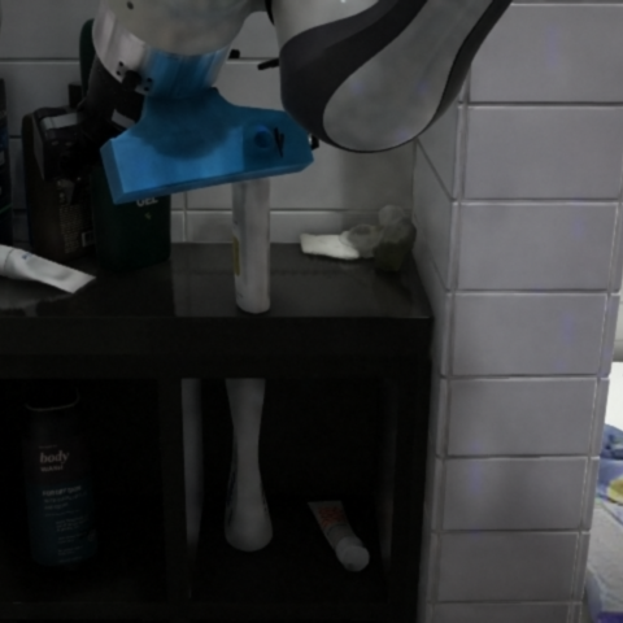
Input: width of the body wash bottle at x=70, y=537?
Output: 6.2 cm
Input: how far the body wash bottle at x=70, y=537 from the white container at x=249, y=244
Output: 35.7 cm
